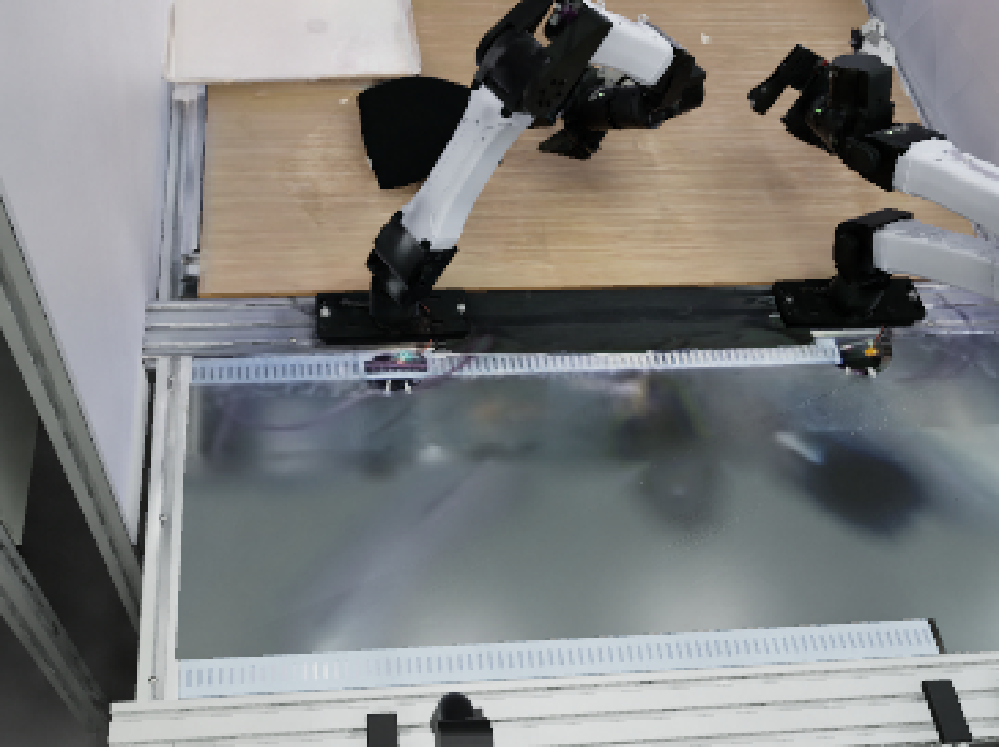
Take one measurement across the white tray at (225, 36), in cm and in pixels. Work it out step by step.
Real size ≈ 39.1 cm
Edge pixels: (167, 22), (412, 14)
Size in pixels = √((412 - 167)² + (22 - 14)²) = 245 px
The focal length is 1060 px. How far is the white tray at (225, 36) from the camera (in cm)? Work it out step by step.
Depth = focal length · real size / size in pixels = 1060 · 39.1 / 245 = 169.2 cm
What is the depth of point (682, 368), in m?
1.37
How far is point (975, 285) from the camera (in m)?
1.19
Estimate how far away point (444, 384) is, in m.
1.34
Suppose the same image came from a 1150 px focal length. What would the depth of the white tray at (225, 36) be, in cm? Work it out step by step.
Depth = focal length · real size / size in pixels = 1150 · 39.1 / 245 = 183.5 cm
